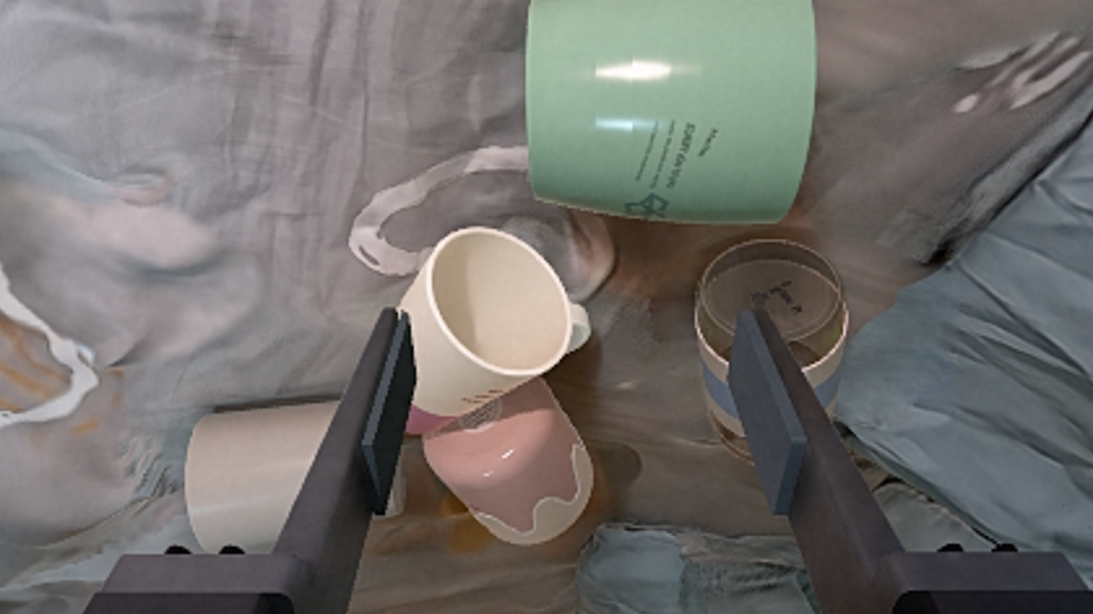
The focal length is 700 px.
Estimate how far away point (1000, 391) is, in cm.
41.8
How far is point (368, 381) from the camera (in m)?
0.144
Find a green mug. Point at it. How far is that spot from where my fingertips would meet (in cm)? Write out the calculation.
Where the fingertips would meet: pixel (574, 347), depth ≈ 17.3 cm
Green mug: pixel (605, 133), depth ≈ 22.3 cm
Ahead = object depth - fingertip depth = 22.3 - 17.3 = 5.0 cm
Right of the fingertips ≈ 1.2 cm
Down from the fingertips ≈ -6.2 cm
Total distance = sqrt(ahead^2 + right^2 + down^2) = sqrt(5.0^2 + 1.2^2 + (-6.2)^2) = 8.1 cm
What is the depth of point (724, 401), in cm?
39.1
